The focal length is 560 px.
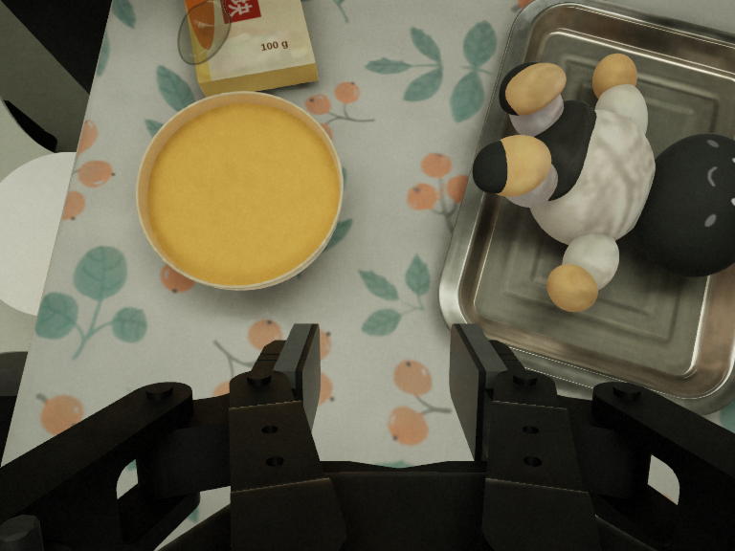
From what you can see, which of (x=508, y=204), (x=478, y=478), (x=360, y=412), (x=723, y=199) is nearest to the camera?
(x=478, y=478)

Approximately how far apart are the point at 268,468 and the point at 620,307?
32.4 centimetres

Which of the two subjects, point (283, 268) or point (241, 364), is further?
point (241, 364)

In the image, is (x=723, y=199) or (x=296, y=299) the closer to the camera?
(x=723, y=199)

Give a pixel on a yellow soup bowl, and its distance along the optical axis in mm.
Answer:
[249,177], 324 mm

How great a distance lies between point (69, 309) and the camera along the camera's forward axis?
0.354 metres

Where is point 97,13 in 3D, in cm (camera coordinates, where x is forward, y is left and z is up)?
(53.9, 26.0, 25.1)

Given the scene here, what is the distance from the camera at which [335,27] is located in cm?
39.6

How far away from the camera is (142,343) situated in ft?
1.150

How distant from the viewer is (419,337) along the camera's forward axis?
0.351 metres

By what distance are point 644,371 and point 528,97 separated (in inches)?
7.04

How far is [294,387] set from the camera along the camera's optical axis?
0.404 ft

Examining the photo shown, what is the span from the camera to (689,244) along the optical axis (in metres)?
0.300

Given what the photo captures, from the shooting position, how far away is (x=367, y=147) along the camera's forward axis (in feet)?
1.240

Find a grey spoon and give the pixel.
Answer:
(194, 28)

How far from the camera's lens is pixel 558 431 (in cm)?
8.5

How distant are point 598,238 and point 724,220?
6.1 cm

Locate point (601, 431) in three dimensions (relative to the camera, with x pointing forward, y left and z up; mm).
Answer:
(106, -44, -30)

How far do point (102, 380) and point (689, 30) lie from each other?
44.2cm
